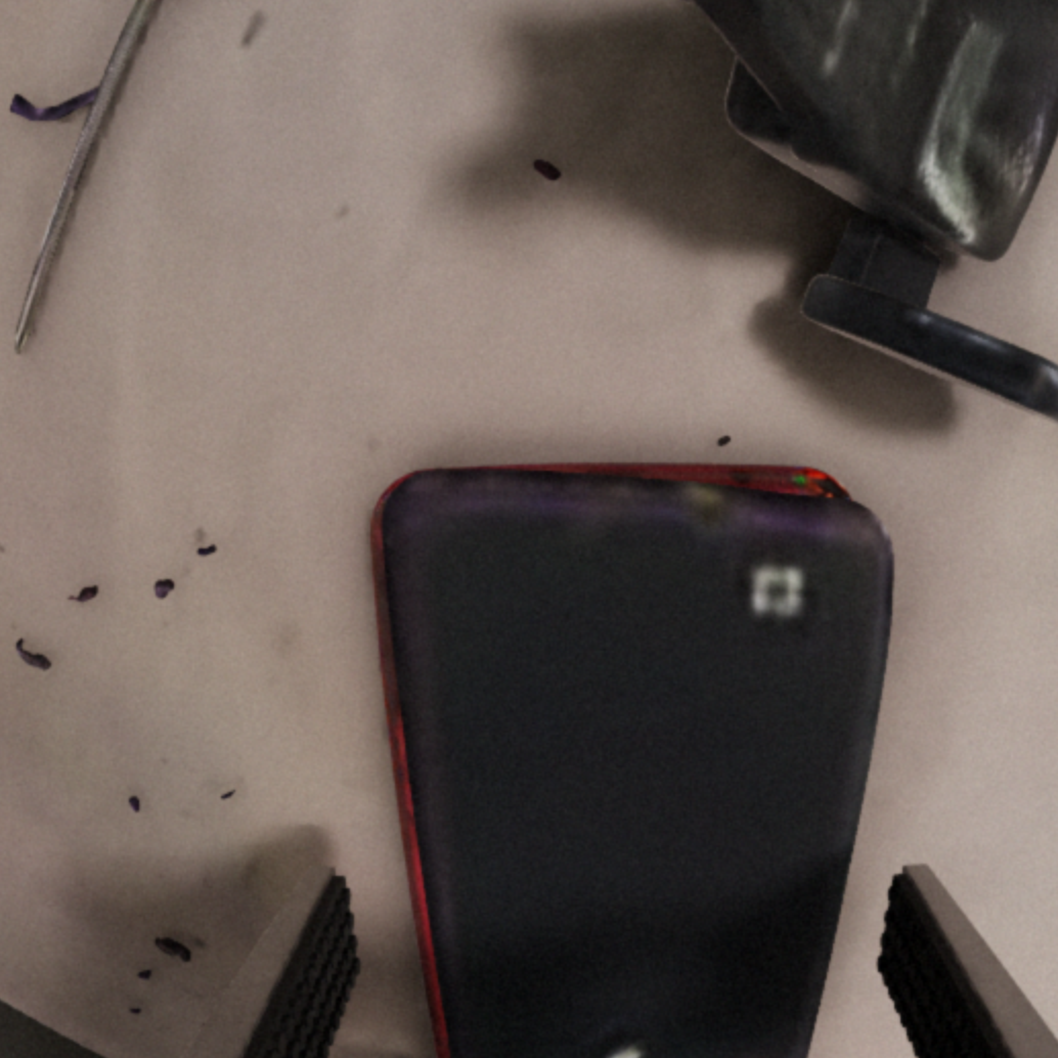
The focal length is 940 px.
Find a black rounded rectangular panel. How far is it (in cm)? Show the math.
Location: (664, 874)
Endpoints: (413, 808), (861, 808)
Size in the image = 861 - 413 = 448 px
Actual size ~ 8.2 cm
Distance = focal length * actual size / size in the image = 940 * 8.2 / 448 = 17.2 cm
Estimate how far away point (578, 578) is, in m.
0.147
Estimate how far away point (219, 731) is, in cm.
17.4
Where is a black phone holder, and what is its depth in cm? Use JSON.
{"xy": [872, 80], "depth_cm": 8.6}
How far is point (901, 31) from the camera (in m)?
0.084
